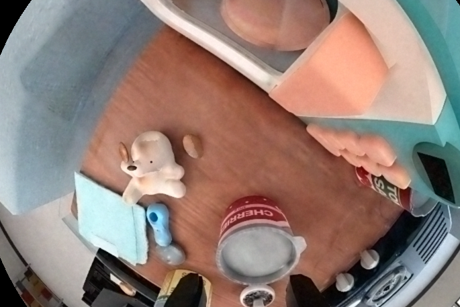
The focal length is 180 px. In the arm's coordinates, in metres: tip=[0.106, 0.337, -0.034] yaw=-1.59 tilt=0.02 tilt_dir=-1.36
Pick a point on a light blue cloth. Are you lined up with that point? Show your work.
Light blue cloth: pixel (102, 208)
Spot straight below the gripper: (244, 247)
Error right in the picture ≈ -0.168 m
Error up in the picture ≈ 0.003 m
Picture right, in the arm's axes = (cos(yaw), sin(yaw)) = (cos(-1.59), sin(-1.59)) = (-0.019, -1.000)
Picture up, in the arm's axes = (-sin(yaw), cos(yaw)) = (1.000, -0.019)
Move = error right × picture right + error up × picture up = -0.168 × (-0.019, -1.000) + 0.003 × (1.000, -0.019) = (0.006, 0.168) m
New position = tip + move = (0.106, 0.337) + (0.006, 0.168) = (0.112, 0.505) m
Distance to move = √(0.006² + 0.168²) = 0.168 m
Lined up (within 0.02 m)? 0.168 ≥ 0.02, so no
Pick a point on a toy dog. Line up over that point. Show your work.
Toy dog: pixel (150, 154)
Spot straight below the gripper: (244, 247)
Error right in the picture ≈ -0.073 m
Error up in the picture ≈ 0.073 m
Picture right, in the arm's axes = (cos(yaw), sin(yaw)) = (cos(-1.59), sin(-1.59)) = (-0.019, -1.000)
Picture up, in the arm's axes = (-sin(yaw), cos(yaw)) = (1.000, -0.019)
Move = error right × picture right + error up × picture up = -0.073 × (-0.019, -1.000) + 0.073 × (1.000, -0.019) = (0.074, 0.072) m
New position = tip + move = (0.106, 0.337) + (0.074, 0.072) = (0.180, 0.409) m
Distance to move = √(0.074² + 0.072²) = 0.103 m
Already lined up (within 0.02 m)? 0.103 ≥ 0.02, so no
